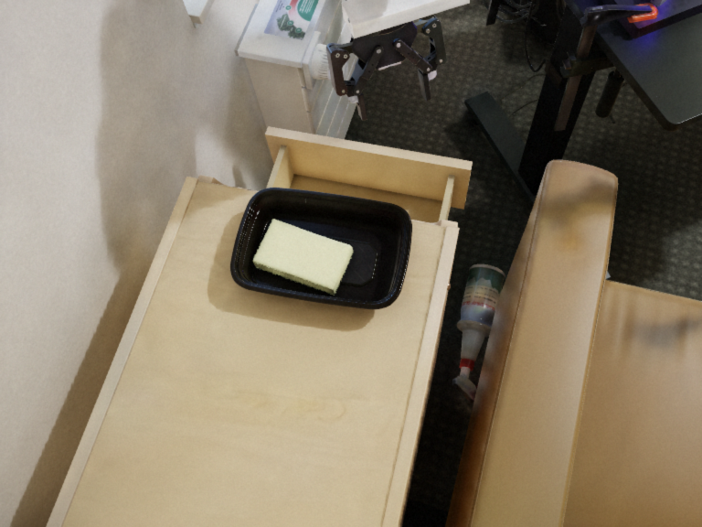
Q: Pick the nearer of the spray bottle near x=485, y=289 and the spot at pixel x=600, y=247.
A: the spot at pixel x=600, y=247
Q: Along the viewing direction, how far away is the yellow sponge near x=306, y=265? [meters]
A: 0.865 m
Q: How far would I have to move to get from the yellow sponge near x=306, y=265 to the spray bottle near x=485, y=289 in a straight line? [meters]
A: 0.787 m
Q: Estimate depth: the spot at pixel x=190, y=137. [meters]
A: 1.137 m
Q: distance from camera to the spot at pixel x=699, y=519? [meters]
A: 1.005 m
